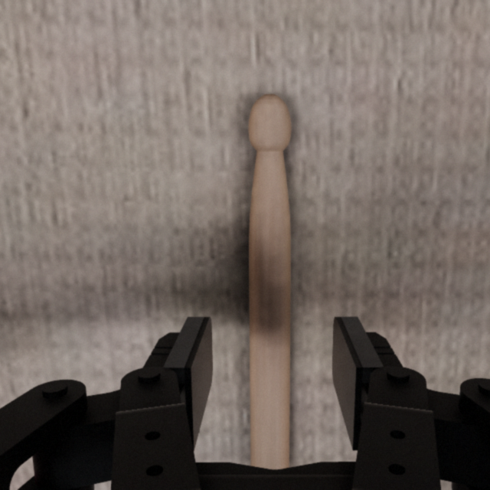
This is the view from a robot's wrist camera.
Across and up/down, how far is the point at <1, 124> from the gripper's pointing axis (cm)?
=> left 9.0 centimeters and up 6.7 centimeters
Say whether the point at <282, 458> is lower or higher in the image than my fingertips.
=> lower
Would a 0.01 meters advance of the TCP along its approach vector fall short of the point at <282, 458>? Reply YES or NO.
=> YES
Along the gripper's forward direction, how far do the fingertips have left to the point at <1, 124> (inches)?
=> 1.4 inches
